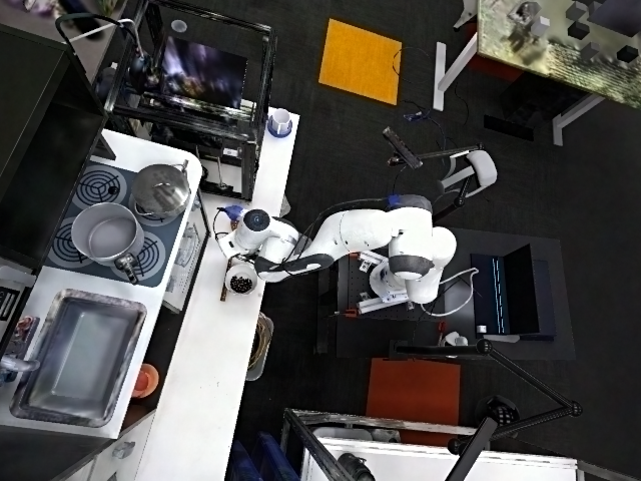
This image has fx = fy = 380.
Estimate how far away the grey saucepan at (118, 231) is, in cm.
78.5
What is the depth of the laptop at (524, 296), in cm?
158.9
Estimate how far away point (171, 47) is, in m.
1.130
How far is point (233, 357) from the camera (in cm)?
134.5
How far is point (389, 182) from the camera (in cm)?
272.2
